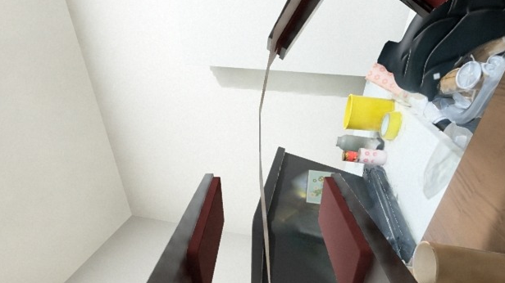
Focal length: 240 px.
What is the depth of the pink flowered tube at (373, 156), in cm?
92.7
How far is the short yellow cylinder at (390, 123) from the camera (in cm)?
84.4
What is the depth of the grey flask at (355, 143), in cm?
95.0
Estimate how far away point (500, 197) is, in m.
0.332
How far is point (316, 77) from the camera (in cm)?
165.4
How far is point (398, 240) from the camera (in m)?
0.637
